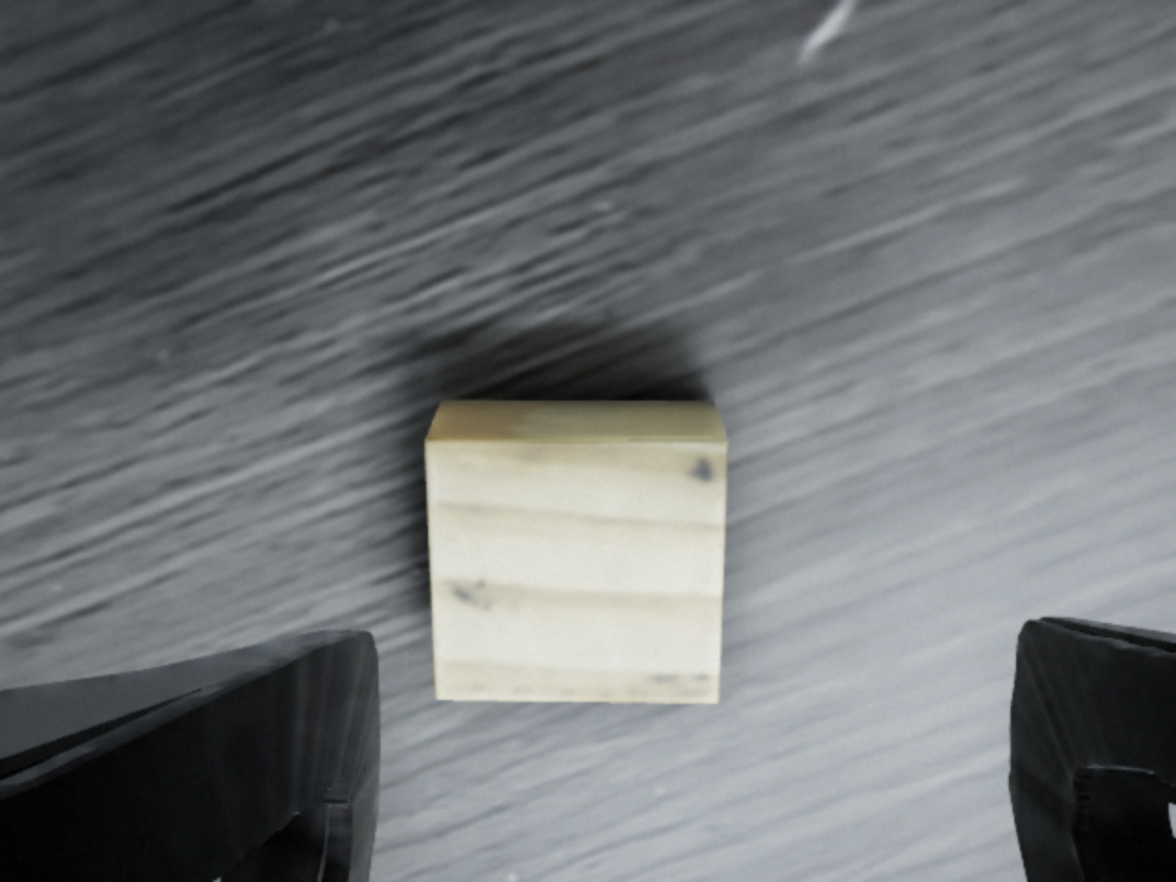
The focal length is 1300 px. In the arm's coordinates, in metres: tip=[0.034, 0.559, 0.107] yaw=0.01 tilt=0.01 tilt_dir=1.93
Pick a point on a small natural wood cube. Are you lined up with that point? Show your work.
Small natural wood cube: at (572, 495)
Spot straight below the gripper: (672, 575)
Error right in the image ≈ -0.010 m
Error up in the image ≈ 0.008 m
Image right, in the arm's axes = (cos(yaw), sin(yaw)) = (cos(0.01), sin(0.01)) = (1.000, 0.010)
Image up, in the arm's axes = (-sin(yaw), cos(yaw)) = (-0.010, 1.000)
Move = error right × image right + error up × image up = -0.010 × (1.000, 0.010) + 0.008 × (-0.010, 1.000) = (-0.010, 0.008) m
Target = tip + move = (0.034, 0.559) + (-0.010, 0.008) = (0.024, 0.567) m
Length of the move = √((-0.010)² + 0.008²) = 0.013 m
Lined up (within 0.02 m)? 0.013 < 0.02, so yes
